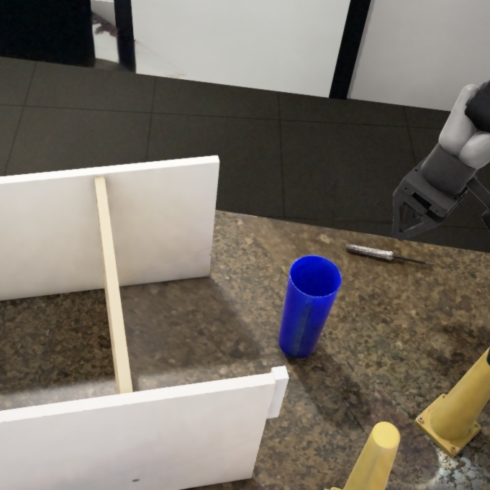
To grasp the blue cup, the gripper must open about 58 millimeters.
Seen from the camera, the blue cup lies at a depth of 925 millimeters.
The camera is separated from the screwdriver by 1133 millimeters.
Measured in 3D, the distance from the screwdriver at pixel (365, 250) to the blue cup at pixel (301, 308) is 253 millimeters.
